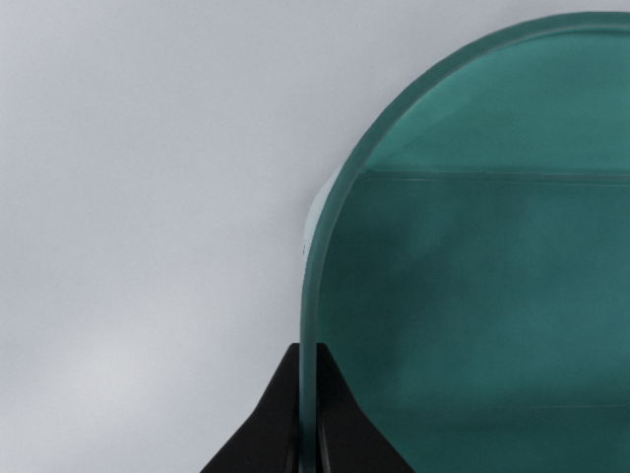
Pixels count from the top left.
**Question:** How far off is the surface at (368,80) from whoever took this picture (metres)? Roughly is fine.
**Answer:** 0.22 m

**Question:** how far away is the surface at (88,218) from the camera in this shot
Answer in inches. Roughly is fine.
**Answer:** 8 in

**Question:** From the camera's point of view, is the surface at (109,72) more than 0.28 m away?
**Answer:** No

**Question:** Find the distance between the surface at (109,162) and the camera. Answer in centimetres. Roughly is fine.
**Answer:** 21 cm

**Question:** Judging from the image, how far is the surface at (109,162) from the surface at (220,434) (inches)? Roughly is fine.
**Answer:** 6 in

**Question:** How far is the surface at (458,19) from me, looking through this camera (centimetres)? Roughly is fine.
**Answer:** 22 cm

